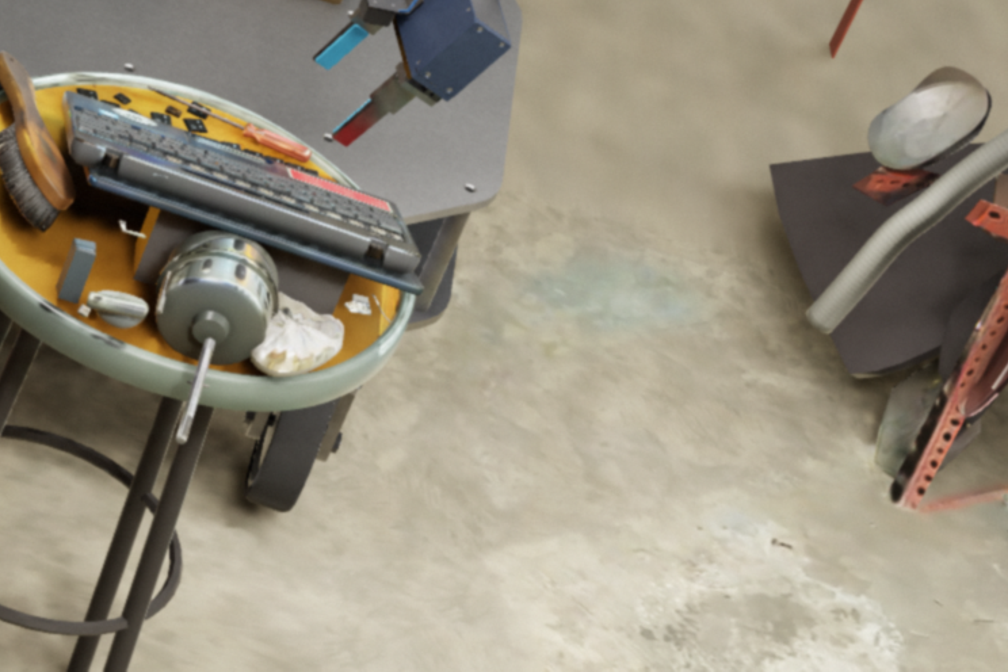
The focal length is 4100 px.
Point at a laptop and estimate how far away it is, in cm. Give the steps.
Pixel: (126, 145)
Edge pixels: (63, 123), (415, 244)
Span in the image = √((415 - 63)² + (244 - 123)²) = 372 px
Actual span ≈ 29.5 cm
Distance from the camera = focal length × actual span / span in the image = 4100 × 29.5 / 372 = 325.1 cm
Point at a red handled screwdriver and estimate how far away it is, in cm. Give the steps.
Pixel: (266, 137)
Edge pixels: (147, 86), (310, 157)
Span in the image = √((310 - 147)² + (157 - 86)²) = 178 px
Actual span ≈ 15.0 cm
Distance from the camera = focal length × actual span / span in the image = 4100 × 15.0 / 178 = 345.5 cm
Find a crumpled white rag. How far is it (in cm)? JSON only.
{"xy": [305, 335], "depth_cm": 317.2}
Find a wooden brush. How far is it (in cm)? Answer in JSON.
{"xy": [34, 172], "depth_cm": 320.9}
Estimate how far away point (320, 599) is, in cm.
391.9
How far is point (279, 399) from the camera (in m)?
3.194
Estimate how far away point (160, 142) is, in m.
3.259
